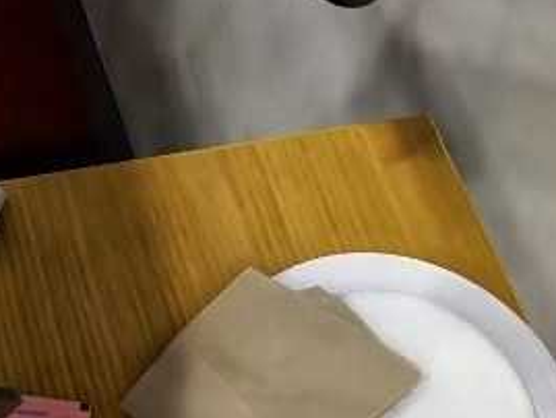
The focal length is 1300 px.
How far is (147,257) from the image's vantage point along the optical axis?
654mm

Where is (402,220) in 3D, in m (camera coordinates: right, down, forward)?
(0.065, 0.006, 0.699)

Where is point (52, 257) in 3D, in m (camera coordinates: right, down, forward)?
(-0.113, 0.024, 0.643)

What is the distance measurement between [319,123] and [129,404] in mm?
428

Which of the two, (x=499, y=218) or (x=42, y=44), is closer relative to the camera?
(x=499, y=218)

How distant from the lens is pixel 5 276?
0.632m

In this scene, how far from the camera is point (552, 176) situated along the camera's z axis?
70.8cm

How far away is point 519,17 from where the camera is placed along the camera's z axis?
0.713m

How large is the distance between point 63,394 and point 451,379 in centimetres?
18.7

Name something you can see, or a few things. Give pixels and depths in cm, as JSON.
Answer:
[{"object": "brown square napkin", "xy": [304, 354], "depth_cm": 62.6}]

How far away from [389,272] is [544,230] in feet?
0.337

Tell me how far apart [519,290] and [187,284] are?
213 millimetres

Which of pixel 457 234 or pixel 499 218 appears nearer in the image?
pixel 457 234

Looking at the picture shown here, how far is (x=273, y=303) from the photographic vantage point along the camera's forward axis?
2.094 feet

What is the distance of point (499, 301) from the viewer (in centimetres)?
67.9

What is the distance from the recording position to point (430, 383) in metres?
0.634

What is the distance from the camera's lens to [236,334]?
2.046ft

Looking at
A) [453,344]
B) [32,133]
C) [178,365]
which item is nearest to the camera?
[178,365]
